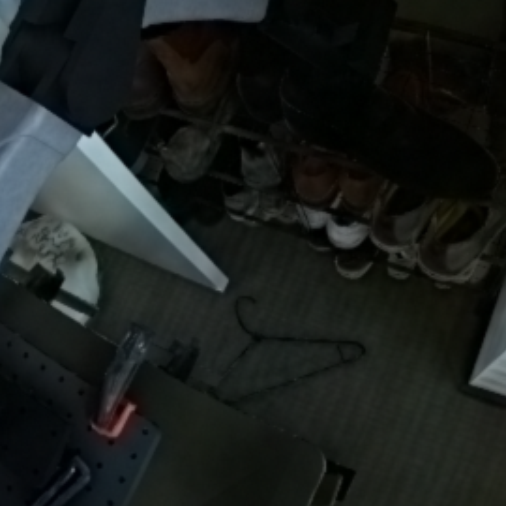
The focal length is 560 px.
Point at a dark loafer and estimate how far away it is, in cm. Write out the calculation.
Pixel: (437, 143)
Opposite edges: (281, 83), (496, 187)
Apparent size = sqrt((496 - 281)^2 + (187 - 83)^2) = 239 px
Physical size ≈ 31.2 cm
Depth = focal length * physical size / apparent size = 560 * 31.2 / 239 = 73.1 cm
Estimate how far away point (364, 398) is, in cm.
112.7
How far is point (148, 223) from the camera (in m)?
0.934
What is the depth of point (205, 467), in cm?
43.8
